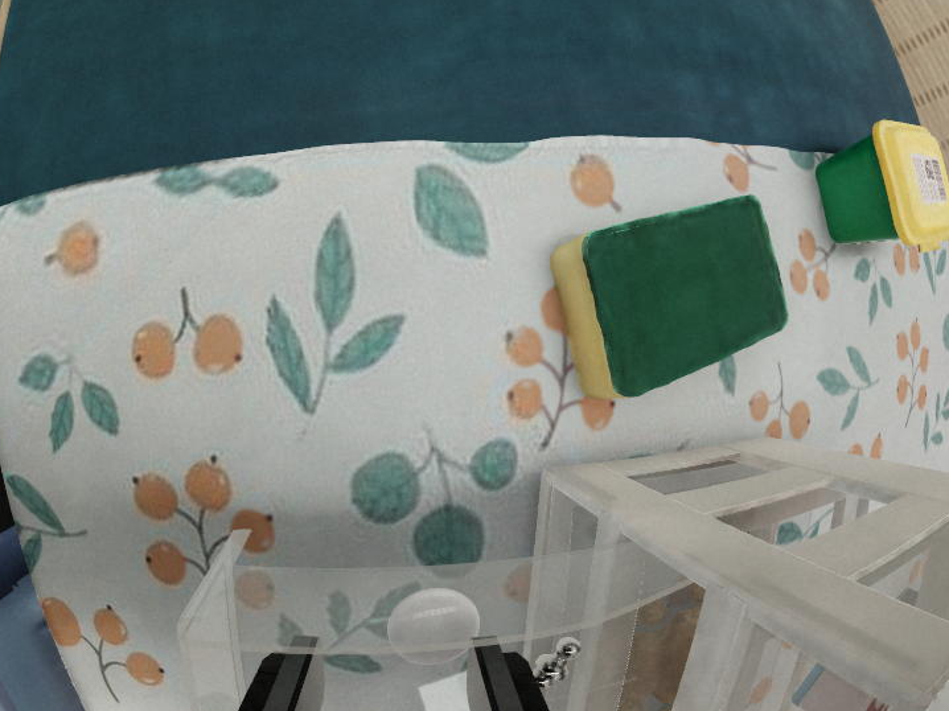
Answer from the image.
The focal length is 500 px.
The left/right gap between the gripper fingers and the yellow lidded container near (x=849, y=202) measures 270 millimeters to the right.
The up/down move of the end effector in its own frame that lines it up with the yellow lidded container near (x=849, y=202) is 169 millimeters up.
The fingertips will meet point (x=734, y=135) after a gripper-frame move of 195 millimeters to the right, 207 millimeters up and 115 millimeters forward.
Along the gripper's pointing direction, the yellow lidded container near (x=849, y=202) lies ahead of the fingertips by 95 millimeters.
